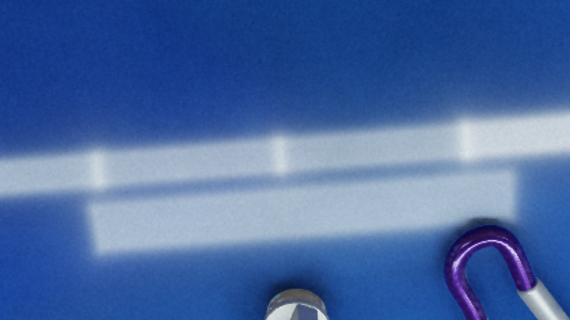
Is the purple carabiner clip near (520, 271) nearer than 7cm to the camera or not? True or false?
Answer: False
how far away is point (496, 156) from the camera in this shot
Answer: 14.0cm
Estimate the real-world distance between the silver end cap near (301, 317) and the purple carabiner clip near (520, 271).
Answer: 3.6cm
